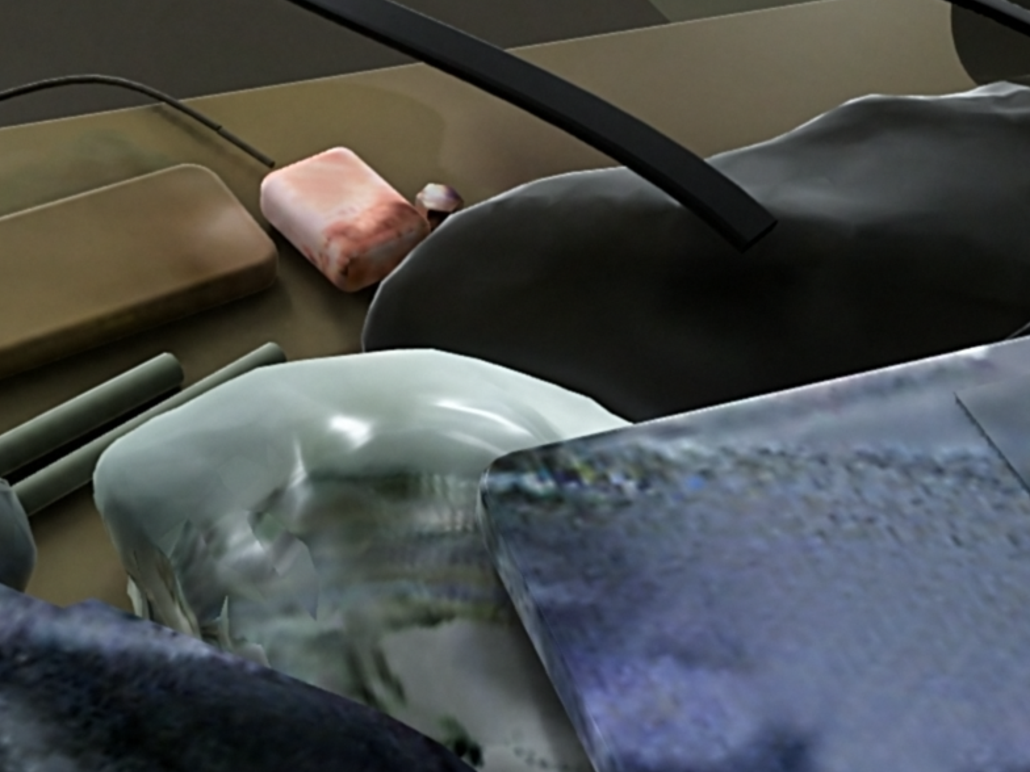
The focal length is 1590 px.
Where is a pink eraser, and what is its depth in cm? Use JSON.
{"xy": [365, 231], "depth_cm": 49.1}
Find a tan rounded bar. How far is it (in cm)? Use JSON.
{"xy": [111, 282], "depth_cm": 47.2}
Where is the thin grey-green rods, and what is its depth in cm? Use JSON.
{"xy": [12, 453], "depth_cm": 42.9}
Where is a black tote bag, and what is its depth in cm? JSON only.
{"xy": [908, 193], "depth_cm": 44.0}
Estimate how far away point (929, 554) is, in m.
0.30
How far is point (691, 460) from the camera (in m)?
0.31
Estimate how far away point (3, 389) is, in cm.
45.5
